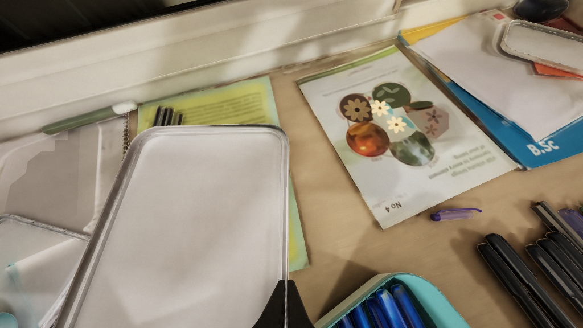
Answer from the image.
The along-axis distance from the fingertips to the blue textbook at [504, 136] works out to 14.5cm.
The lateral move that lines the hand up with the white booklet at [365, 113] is 10.7cm to the right.
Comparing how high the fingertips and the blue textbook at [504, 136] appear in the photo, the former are lower.
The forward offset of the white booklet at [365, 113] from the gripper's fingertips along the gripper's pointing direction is 18.2cm.
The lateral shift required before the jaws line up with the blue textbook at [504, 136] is 26.7cm to the right.
